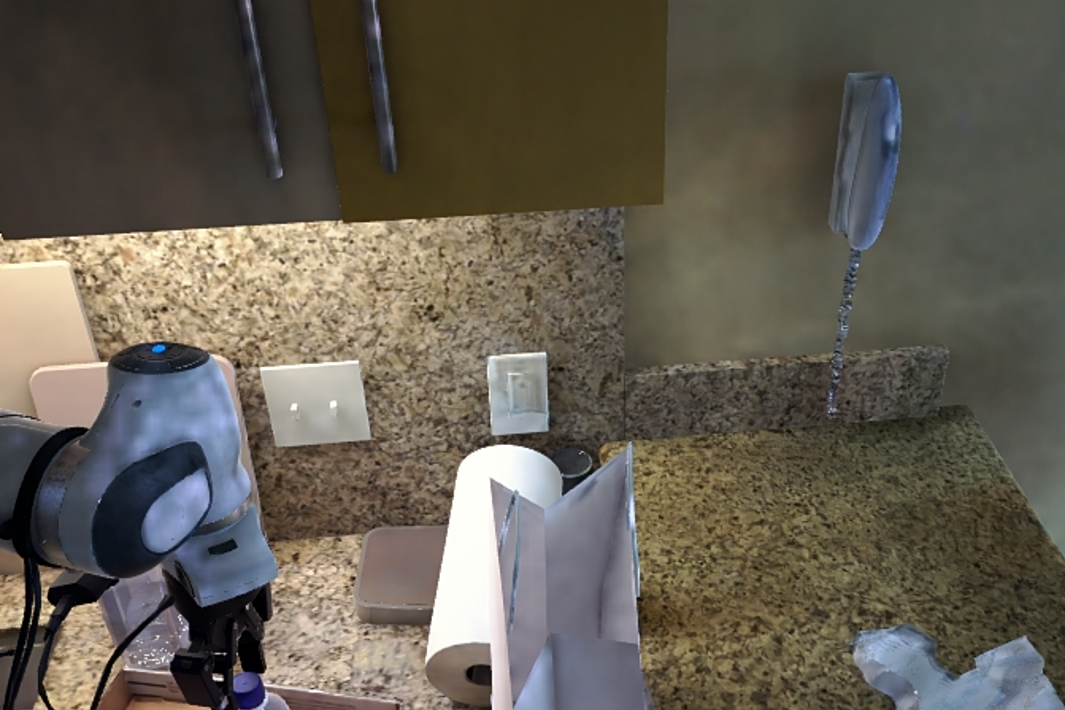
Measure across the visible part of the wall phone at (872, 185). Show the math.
Actual size ≈ 19.8 cm
Edges: (860, 250), (893, 76)
Size in the image = √((893 − 860)² + (250 − 76)²) = 177 px
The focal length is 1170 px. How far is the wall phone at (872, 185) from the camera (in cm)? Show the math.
Distance from the camera = focal length × actual size ÷ size in the image = 1170 × 19.8 ÷ 177 = 130.9 cm
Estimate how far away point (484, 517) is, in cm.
132.8
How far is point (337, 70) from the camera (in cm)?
90.7
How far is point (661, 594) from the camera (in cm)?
128.4
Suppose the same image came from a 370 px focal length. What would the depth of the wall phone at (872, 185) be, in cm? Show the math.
Distance from the camera = focal length × actual size ÷ size in the image = 370 × 19.8 ÷ 177 = 41.4 cm
